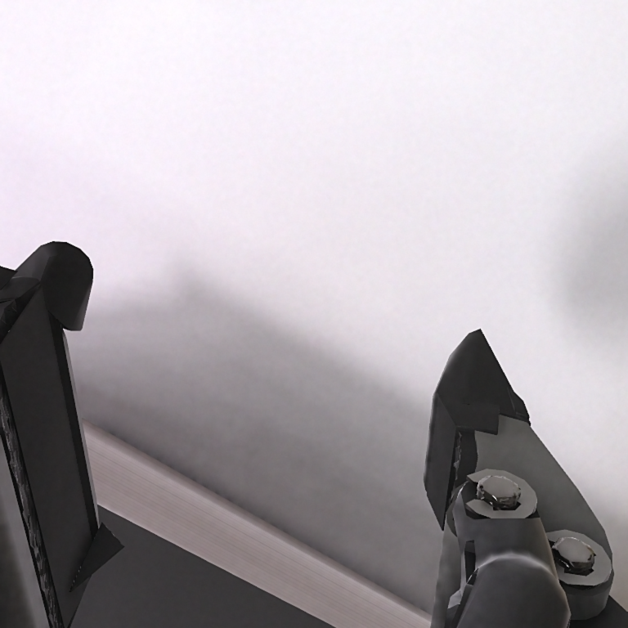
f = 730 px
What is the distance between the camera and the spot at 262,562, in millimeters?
212

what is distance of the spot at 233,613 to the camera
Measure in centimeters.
18.6

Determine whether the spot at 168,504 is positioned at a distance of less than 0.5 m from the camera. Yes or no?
Yes

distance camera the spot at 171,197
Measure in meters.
0.236

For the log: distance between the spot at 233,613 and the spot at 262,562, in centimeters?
2.6

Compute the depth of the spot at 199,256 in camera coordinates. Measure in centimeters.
23.9

